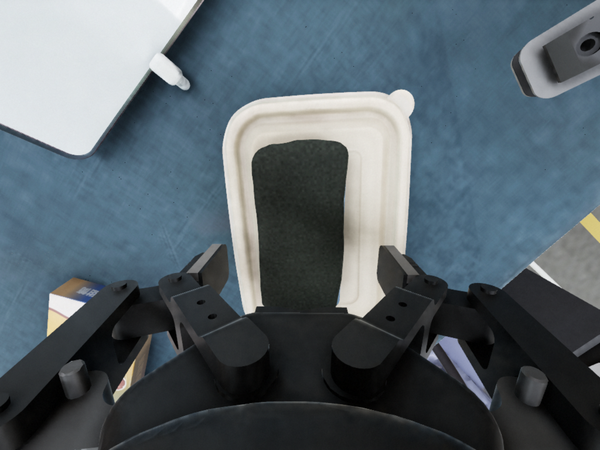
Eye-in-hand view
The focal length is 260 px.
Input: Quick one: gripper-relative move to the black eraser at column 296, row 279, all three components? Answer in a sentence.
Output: It's 0.2 inches left, 0.9 inches down and 0.5 inches forward.
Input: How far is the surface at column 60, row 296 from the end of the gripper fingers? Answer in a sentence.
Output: It measures 9.4 inches.
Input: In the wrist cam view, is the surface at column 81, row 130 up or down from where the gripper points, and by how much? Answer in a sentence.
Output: Go 2.8 inches up.
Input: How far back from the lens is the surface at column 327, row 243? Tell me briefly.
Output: Maybe 6.6 inches.
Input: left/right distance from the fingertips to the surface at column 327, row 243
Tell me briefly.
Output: Around 0.6 inches right.
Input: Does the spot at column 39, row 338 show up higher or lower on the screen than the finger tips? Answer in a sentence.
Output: In the camera image, the spot at column 39, row 338 appears lower than the finger tips.
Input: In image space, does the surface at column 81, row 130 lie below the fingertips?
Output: No.
